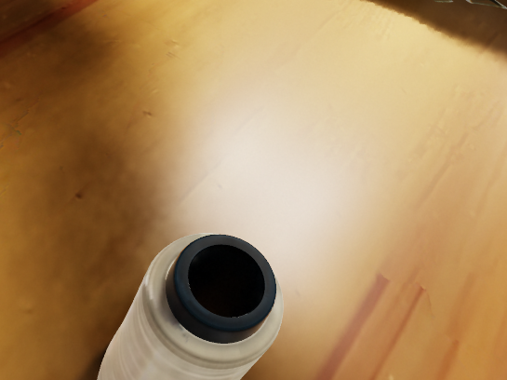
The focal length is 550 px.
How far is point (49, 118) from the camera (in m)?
0.33
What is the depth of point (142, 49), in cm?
38.7
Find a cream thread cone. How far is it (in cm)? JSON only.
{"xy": [184, 360], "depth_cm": 16.3}
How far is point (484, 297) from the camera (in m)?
0.37
